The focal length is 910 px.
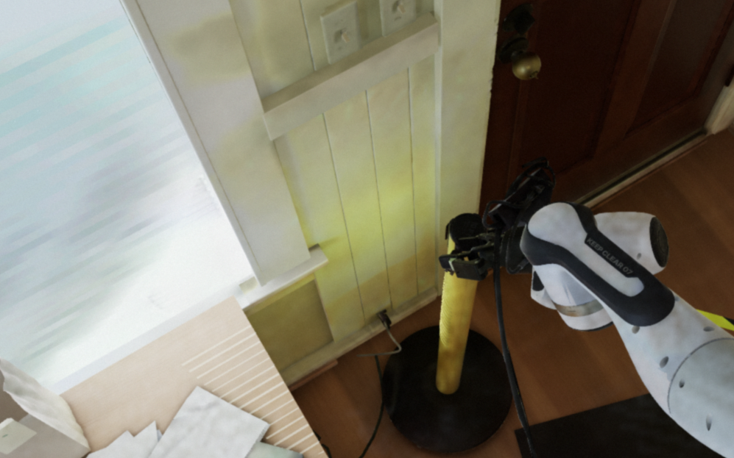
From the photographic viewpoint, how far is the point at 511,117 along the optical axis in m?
1.930

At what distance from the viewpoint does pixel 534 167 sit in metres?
1.296

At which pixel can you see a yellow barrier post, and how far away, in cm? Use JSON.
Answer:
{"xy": [457, 366], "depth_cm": 216.0}

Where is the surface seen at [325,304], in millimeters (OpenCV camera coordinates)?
(-100, 181, 2177)

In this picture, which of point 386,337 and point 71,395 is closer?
point 71,395

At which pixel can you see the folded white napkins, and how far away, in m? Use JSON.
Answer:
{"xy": [183, 451], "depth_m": 1.665}

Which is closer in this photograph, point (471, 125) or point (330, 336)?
point (471, 125)

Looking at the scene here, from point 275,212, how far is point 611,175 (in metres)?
1.313

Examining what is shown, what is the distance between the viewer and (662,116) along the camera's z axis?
8.006 feet

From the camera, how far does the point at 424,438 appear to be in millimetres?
2361

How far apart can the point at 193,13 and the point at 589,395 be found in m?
1.694

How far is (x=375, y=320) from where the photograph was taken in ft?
8.090

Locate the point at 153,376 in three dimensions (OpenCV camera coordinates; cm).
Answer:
(-40.7, 28.2, 174.5)

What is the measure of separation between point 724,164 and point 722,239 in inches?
9.77

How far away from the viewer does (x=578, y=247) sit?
3.522 ft

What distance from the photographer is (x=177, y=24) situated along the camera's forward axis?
1.111 metres

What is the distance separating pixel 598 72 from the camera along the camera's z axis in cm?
201.9

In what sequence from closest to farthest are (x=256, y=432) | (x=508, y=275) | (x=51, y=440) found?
1. (x=51, y=440)
2. (x=256, y=432)
3. (x=508, y=275)

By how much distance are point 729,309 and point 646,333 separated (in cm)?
168.1
